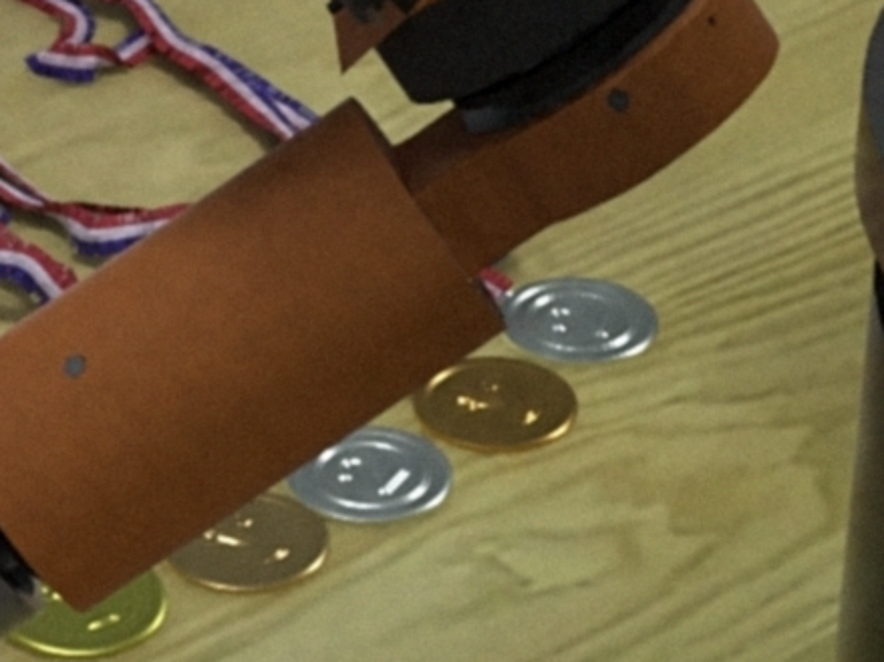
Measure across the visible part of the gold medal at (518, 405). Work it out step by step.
Real size ≈ 3.7 cm
Endpoints: (412, 405), (577, 405)
Apparent size = 577 - 412 = 165 px
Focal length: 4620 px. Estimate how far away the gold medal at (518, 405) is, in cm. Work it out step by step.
Depth = focal length · real size / apparent size = 4620 · 3.7 / 165 = 103.6 cm
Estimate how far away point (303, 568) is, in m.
0.995
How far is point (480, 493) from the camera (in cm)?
102.3
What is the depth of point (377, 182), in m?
0.694
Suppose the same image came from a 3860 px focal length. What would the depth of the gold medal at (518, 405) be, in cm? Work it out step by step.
Depth = focal length · real size / apparent size = 3860 · 3.7 / 165 = 86.6 cm
